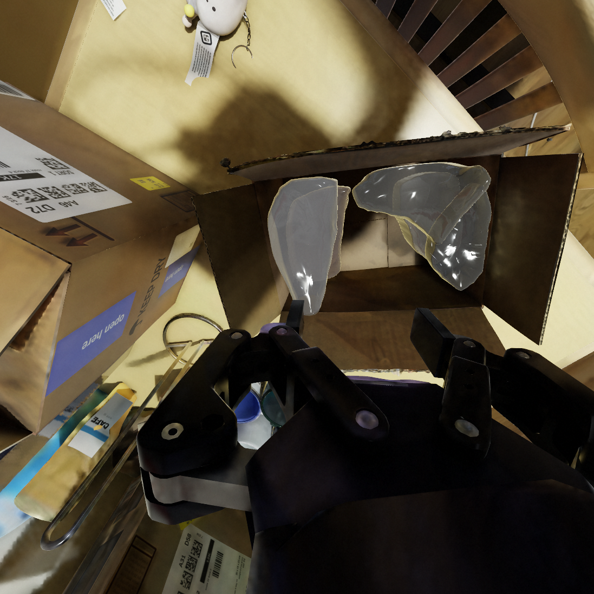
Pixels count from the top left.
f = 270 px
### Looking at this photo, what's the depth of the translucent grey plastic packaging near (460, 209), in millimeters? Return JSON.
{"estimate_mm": 244}

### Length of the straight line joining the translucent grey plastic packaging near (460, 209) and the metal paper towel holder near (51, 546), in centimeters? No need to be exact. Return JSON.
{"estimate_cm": 49}

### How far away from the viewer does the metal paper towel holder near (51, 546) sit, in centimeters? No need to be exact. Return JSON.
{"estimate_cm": 28}

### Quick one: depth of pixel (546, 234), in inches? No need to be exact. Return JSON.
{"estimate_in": 8}

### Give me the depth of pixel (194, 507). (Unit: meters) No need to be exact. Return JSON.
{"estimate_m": 0.08}

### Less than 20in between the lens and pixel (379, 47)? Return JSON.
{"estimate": true}

